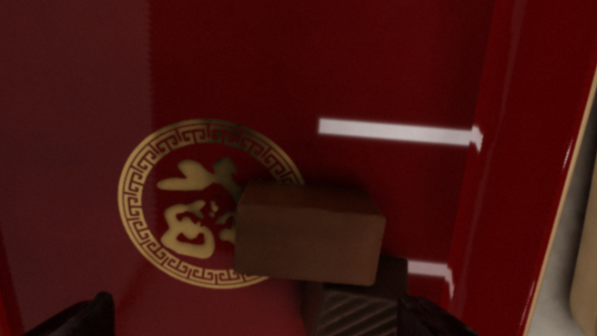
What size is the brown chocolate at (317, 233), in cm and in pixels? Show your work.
Physical span ≈ 3.6 cm
Edges: (235, 226), (382, 239)
Apparent span = √((382 − 235)² + (239 − 226)²) = 148 px
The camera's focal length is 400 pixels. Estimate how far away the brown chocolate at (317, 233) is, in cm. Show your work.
Depth = focal length × physical span ÷ apparent span = 400 × 3.6 ÷ 148 = 9.7 cm
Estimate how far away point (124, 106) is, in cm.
10.9
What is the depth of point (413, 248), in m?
0.12
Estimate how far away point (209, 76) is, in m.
0.10
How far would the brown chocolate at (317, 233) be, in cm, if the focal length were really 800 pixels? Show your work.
Depth = focal length × physical span ÷ apparent span = 800 × 3.6 ÷ 148 = 19.5 cm
